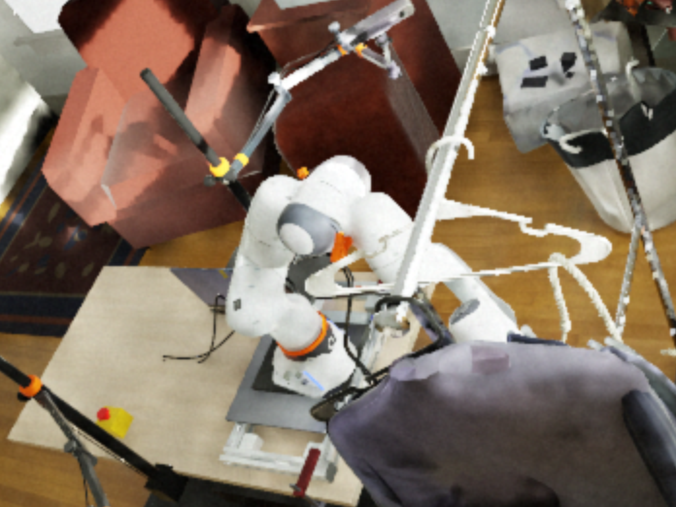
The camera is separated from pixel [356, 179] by 5.4 feet.
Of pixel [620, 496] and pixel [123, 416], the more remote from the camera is pixel [123, 416].
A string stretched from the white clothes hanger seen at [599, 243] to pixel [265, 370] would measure 3.9 feet.
